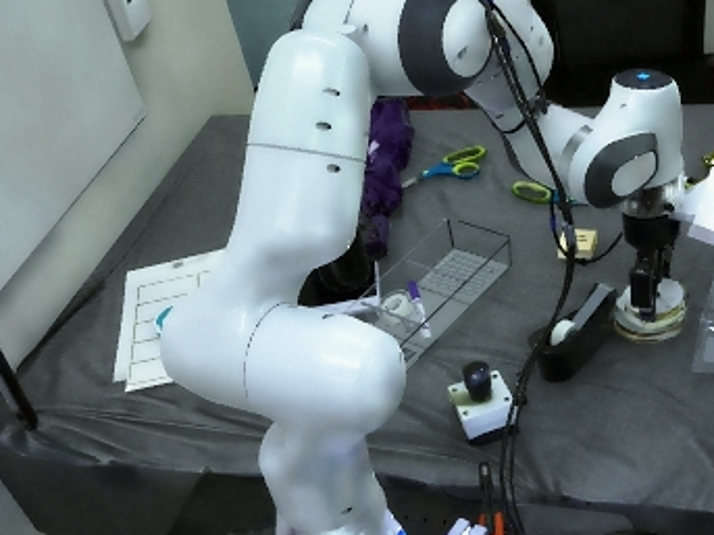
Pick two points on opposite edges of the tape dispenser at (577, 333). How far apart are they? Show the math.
Real span ≈ 16.2 cm
Opposite edges: (540, 376), (616, 291)
Span in pixels = √((616 - 540)² + (376 - 291)²) = 114 px
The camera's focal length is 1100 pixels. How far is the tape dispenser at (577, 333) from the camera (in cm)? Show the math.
Distance from the camera = focal length · real span / span in pixels = 1100 · 16.2 / 114 = 156.3 cm
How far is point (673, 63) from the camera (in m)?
2.580
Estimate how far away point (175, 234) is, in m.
1.992
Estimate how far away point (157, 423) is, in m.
1.626
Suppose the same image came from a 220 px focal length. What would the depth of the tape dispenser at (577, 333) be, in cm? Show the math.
Distance from the camera = focal length · real span / span in pixels = 220 · 16.2 / 114 = 31.3 cm
